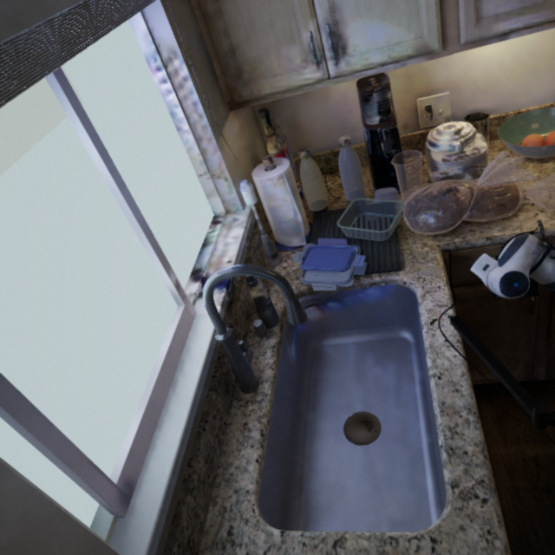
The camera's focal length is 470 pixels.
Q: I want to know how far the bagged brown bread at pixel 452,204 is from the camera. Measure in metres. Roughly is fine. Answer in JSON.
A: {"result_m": 1.5}
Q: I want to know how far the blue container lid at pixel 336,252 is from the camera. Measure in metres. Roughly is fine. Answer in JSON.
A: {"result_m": 1.6}
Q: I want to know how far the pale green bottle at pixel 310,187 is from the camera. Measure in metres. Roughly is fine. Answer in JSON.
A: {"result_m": 1.8}
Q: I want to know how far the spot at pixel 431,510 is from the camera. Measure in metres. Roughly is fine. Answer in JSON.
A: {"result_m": 1.2}
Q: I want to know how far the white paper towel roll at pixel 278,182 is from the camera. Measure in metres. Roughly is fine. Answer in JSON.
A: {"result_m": 1.6}
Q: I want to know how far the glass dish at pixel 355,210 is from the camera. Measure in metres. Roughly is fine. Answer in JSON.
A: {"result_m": 1.7}
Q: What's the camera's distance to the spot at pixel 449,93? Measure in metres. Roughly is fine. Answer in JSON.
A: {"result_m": 1.8}
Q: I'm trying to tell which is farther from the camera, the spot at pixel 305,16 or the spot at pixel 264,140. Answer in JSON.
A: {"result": "spot at pixel 264,140"}
